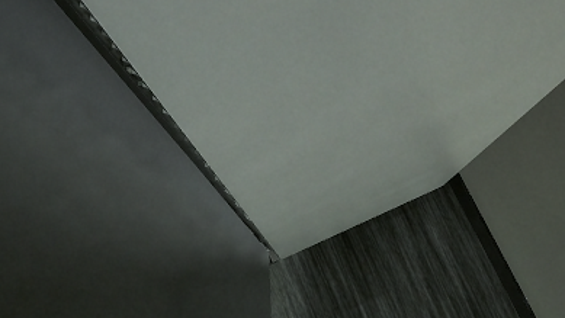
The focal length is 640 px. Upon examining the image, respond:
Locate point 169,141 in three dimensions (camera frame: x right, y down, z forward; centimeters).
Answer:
(-7.5, -1.2, 42.8)

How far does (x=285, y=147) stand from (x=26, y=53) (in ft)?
0.925

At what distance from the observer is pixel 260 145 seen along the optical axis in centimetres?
44.1

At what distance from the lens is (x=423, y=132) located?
2.228 ft

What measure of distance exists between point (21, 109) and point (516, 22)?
334mm

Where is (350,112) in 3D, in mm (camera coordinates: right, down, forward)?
(49, -34, 462)

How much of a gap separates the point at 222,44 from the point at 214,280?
0.380 metres

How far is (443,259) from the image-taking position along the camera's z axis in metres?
1.628

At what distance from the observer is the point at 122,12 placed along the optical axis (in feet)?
0.677

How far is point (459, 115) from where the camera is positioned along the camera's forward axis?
2.213 ft

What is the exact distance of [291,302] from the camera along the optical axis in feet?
5.325

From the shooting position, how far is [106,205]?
288 millimetres

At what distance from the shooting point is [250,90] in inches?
12.93

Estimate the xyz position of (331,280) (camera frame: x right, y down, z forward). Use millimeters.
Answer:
(124, 303, 1629)

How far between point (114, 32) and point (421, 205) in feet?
4.952

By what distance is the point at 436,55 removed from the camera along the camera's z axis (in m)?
0.417
